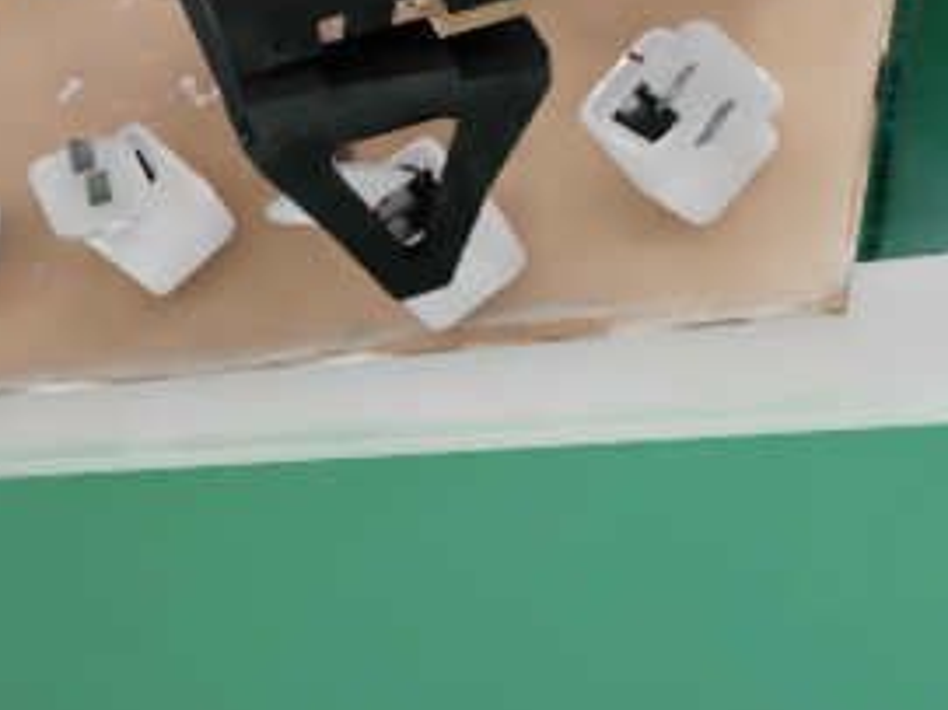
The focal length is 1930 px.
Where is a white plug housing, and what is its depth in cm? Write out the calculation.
Location: (183, 232)
Edge pixels: (91, 241), (174, 157)
Apparent size = √((174 - 91)² + (241 - 157)²) = 118 px
Physical size ≈ 3.3 cm
Depth = focal length × physical size / apparent size = 1930 × 3.3 / 118 = 54.0 cm
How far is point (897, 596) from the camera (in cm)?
42.2
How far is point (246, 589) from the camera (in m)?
0.508
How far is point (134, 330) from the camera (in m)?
0.559
